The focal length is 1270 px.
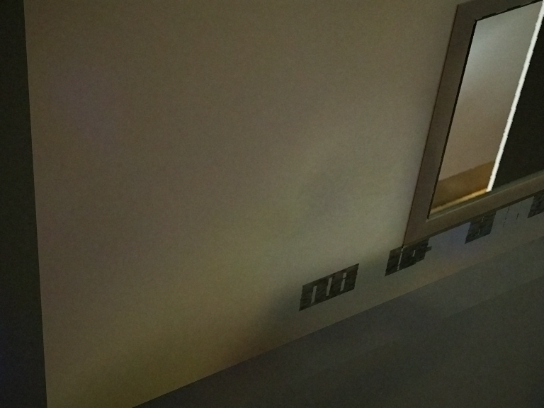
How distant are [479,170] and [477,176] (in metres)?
0.017

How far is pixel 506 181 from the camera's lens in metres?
2.779

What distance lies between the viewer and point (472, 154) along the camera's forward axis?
8.635 ft

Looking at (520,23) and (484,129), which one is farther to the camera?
(484,129)

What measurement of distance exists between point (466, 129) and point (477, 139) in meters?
0.054

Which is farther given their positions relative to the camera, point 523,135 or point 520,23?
point 523,135

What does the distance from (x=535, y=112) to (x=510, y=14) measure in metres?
0.335

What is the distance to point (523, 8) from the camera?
2.392 m

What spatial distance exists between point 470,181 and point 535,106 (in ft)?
0.680

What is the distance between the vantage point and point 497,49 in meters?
2.436

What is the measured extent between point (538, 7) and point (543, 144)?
0.427 meters

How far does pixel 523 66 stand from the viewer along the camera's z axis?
2519 mm

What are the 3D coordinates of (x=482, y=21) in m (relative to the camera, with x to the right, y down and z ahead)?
(0.388, -0.337, 2.351)

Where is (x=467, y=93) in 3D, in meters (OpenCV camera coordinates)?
(0.380, -0.215, 2.478)

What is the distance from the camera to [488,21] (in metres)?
2.361

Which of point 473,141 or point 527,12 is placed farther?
point 473,141

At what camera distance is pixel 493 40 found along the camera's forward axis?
2.408 meters

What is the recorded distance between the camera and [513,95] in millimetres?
2570

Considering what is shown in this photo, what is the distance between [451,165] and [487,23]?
14.19 inches

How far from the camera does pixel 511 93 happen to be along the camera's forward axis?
255.9 centimetres

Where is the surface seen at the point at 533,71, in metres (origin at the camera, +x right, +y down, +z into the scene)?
(0.525, -0.267, 2.551)
